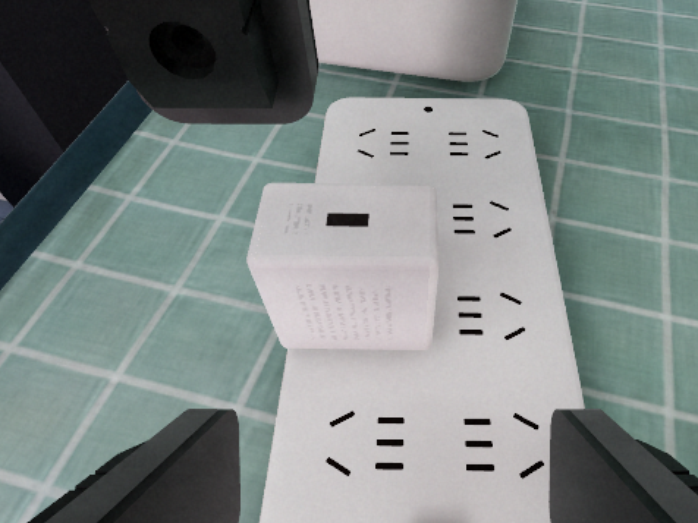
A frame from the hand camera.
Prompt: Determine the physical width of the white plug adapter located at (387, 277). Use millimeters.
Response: Just about 46 millimeters.

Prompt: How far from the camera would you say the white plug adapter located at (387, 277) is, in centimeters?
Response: 13.0 centimeters or so.

